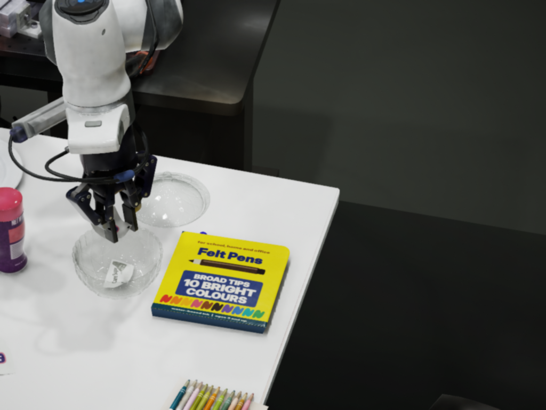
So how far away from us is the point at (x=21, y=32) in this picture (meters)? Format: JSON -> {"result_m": 2.87}
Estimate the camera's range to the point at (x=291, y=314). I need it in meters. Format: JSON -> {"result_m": 2.41}
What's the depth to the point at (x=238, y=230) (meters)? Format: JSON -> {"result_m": 2.54}
